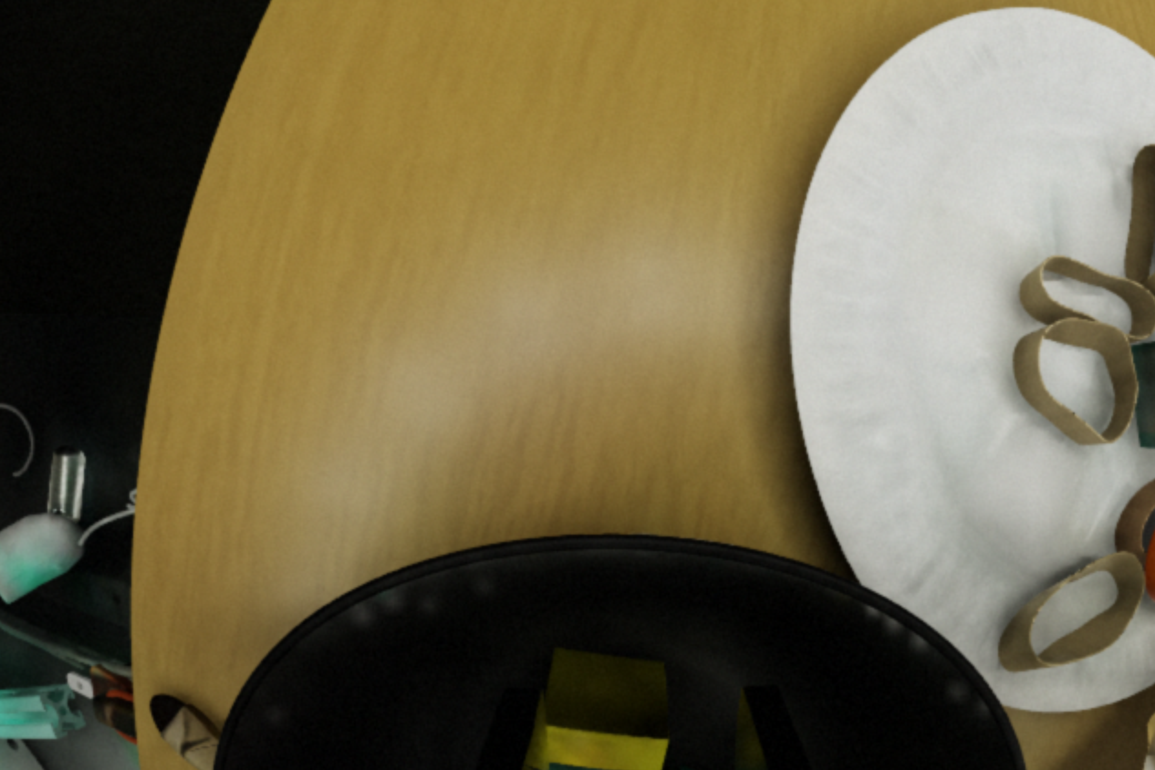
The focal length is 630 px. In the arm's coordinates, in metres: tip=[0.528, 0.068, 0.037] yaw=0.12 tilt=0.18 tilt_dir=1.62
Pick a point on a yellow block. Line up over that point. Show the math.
Yellow block: at (628, 712)
Where the gripper would land: (636, 653)
Gap right in the picture: about -0.003 m
Gap up in the picture: about -0.006 m
Picture right, in the arm's axes = (cos(yaw), sin(yaw)) = (cos(0.12), sin(0.12)) = (0.993, 0.120)
Picture up, in the arm's axes = (-sin(yaw), cos(yaw)) = (-0.120, 0.993)
Move = gap right * picture right + gap up * picture up = -0.003 * (0.993, 0.120) + (-0.006) * (-0.120, 0.993) = (-0.002, -0.006) m
New position = tip + move = (0.528, 0.068) + (-0.002, -0.006) = (0.526, 0.062) m
Length of the move = sqrt((-0.002)^2 + (-0.006)^2) = 0.006 m
Lined up to begin with (within 0.02 m)? 0.006 < 0.02, so yes
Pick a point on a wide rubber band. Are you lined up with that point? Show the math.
Wide rubber band: at (1124, 577)
Where the gripper would land: (636, 653)
Gap right in the picture: about 0.155 m
Gap up in the picture: about 0.006 m
Picture right, in the arm's axes = (cos(yaw), sin(yaw)) = (cos(0.12), sin(0.12)) = (0.993, 0.120)
Picture up, in the arm's axes = (-sin(yaw), cos(yaw)) = (-0.120, 0.993)
Move = gap right * picture right + gap up * picture up = 0.155 * (0.993, 0.120) + 0.006 * (-0.120, 0.993) = (0.153, 0.025) m
New position = tip + move = (0.528, 0.068) + (0.153, 0.025) = (0.681, 0.093) m
Length of the move = sqrt(0.153^2 + 0.025^2) = 0.155 m
Lined up (within 0.02 m)? 0.155 >= 0.02, so no
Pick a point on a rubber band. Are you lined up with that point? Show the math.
Rubber band: at (1110, 342)
Where the gripper would land: (636, 653)
Gap right in the picture: about 0.143 m
Gap up in the picture: about 0.081 m
Picture right, in the arm's axes = (cos(yaw), sin(yaw)) = (cos(0.12), sin(0.12)) = (0.993, 0.120)
Picture up, in the arm's axes = (-sin(yaw), cos(yaw)) = (-0.120, 0.993)
Move = gap right * picture right + gap up * picture up = 0.143 * (0.993, 0.120) + 0.081 * (-0.120, 0.993) = (0.132, 0.098) m
New position = tip + move = (0.528, 0.068) + (0.132, 0.098) = (0.660, 0.166) m
Length of the move = sqrt(0.132^2 + 0.098^2) = 0.164 m
Lined up (within 0.02 m)? 0.164 >= 0.02, so no
